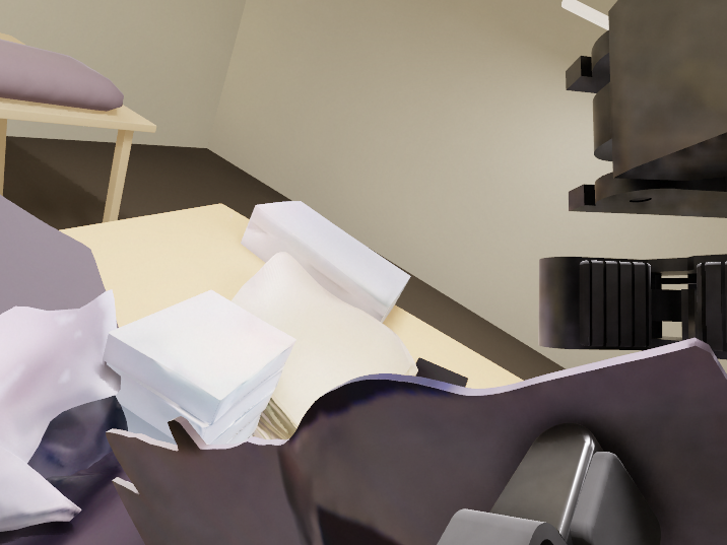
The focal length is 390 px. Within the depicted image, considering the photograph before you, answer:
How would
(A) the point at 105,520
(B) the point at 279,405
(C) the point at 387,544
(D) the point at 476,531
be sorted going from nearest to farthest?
(D) the point at 476,531 < (C) the point at 387,544 < (A) the point at 105,520 < (B) the point at 279,405

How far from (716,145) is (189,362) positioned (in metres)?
0.450

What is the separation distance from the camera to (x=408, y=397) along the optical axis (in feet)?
0.327

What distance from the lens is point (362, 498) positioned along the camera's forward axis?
0.125 meters

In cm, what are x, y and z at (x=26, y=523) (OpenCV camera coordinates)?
(-24.9, 19.1, 33.5)

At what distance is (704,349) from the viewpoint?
2.15 inches

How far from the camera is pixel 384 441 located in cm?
11.1

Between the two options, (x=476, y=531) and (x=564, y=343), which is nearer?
(x=476, y=531)

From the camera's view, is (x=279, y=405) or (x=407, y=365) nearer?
(x=279, y=405)

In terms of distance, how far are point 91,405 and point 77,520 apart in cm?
10.6

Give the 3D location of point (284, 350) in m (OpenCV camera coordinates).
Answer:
(-0.090, 0.097, 0.494)

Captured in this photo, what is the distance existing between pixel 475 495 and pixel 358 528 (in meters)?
0.056

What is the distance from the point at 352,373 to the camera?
2.156ft

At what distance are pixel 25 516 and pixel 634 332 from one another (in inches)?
17.30

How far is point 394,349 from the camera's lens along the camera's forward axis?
777 millimetres

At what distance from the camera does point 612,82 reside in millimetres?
47

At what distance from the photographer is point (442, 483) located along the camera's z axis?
101 millimetres
